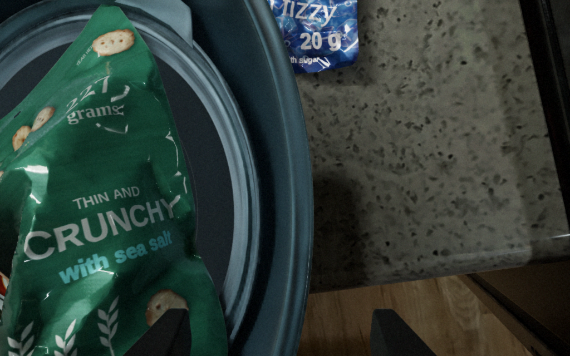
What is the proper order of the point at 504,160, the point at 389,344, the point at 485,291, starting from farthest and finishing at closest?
1. the point at 485,291
2. the point at 504,160
3. the point at 389,344

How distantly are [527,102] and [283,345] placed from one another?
18.4cm

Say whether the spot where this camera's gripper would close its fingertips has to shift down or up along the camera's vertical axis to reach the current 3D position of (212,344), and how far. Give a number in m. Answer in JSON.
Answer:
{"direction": "down", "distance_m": 0.033}

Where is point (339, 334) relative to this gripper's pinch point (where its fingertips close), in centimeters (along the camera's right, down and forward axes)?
(13.3, 34.7, 99.5)

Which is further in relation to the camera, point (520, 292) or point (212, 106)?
point (520, 292)

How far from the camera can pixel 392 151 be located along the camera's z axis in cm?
24.3

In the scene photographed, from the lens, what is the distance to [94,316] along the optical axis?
0.524 ft

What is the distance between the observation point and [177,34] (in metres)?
0.21

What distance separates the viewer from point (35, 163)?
17.0cm

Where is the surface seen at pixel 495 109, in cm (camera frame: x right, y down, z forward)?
(10.9, -3.6, 23.3)

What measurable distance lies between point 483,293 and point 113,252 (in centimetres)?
48.6

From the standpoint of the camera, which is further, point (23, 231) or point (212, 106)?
point (212, 106)

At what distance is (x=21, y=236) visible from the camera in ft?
0.53

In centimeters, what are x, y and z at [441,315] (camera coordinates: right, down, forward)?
(36.3, 31.9, 104.7)

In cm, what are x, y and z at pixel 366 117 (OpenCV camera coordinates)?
(4.5, -3.3, 24.7)

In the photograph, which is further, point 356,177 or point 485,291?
point 485,291

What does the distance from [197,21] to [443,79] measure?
0.425 feet

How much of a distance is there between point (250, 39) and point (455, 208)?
14.0 centimetres

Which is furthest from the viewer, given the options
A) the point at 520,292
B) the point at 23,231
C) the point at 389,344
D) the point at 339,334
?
the point at 339,334

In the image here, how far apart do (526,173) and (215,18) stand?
0.17 meters

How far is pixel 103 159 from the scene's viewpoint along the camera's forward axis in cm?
18.3

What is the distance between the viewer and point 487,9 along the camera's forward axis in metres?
0.24

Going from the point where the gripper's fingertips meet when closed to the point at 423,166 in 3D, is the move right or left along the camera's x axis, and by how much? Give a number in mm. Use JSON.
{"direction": "right", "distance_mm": 74}

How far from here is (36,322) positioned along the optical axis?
0.16 m

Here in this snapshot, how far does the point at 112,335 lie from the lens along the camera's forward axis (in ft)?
0.54

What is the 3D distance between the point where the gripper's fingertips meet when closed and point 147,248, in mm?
96

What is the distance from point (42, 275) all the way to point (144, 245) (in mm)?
36
